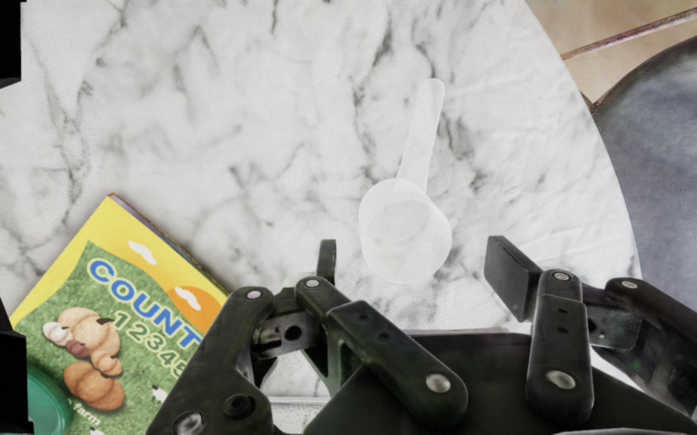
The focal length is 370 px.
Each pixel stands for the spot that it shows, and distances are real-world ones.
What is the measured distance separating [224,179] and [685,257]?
2.330ft

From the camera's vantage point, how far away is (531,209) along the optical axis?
0.760 feet

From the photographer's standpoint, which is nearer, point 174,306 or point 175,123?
point 175,123

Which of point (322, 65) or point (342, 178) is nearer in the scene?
point (322, 65)

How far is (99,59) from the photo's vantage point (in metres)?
0.199

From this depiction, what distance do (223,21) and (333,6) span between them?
5.9 cm

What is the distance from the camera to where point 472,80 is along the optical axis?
0.206m

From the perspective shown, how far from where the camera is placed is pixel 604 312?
11.6 centimetres

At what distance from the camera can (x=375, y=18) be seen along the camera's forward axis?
0.195m

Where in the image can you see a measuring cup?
[403,209]

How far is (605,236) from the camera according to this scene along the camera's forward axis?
0.239 m

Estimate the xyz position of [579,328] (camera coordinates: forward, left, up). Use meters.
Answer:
(0.090, -0.057, -0.027)

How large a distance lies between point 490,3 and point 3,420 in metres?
0.234

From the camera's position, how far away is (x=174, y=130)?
212mm

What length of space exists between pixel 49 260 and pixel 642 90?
0.640 meters

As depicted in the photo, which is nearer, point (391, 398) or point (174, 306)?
point (391, 398)

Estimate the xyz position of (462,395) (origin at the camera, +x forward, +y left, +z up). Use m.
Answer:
(0.072, -0.022, -0.035)

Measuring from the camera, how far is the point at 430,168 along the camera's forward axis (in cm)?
22.2
